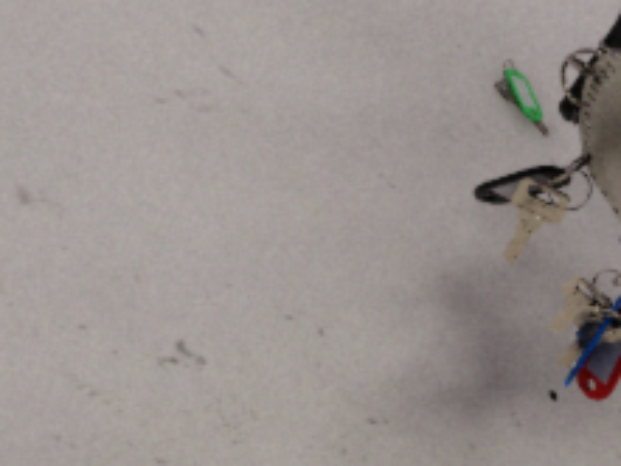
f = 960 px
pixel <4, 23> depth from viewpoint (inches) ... 19.2
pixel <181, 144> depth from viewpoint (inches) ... 19.4
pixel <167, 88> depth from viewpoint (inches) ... 20.2
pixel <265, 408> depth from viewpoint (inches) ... 16.6
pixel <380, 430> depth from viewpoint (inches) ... 17.4
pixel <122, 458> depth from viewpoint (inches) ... 14.8
